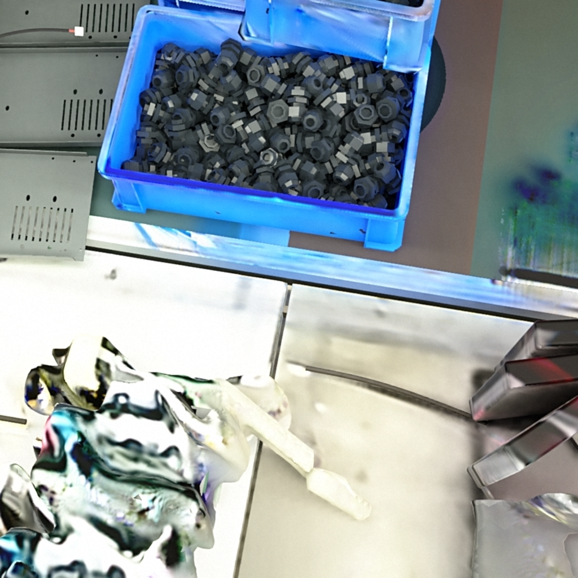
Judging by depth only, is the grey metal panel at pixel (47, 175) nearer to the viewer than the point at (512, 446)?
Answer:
No.
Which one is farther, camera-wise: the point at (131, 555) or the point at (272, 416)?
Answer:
Of the pair the point at (131, 555) and the point at (272, 416), the one farther out is the point at (272, 416).
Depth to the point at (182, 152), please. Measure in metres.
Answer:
The camera sees the point at (182, 152) at a depth of 0.850 metres.
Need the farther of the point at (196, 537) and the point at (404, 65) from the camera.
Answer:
Between the point at (196, 537) and the point at (404, 65), the object deeper in the scene is the point at (404, 65).
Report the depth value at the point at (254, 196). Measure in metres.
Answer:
In camera coordinates, the point at (254, 196) has a depth of 0.788 metres.
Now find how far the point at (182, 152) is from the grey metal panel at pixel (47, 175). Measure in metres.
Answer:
Straight-line distance, the grey metal panel at pixel (47, 175) to the point at (182, 152): 0.142 metres.
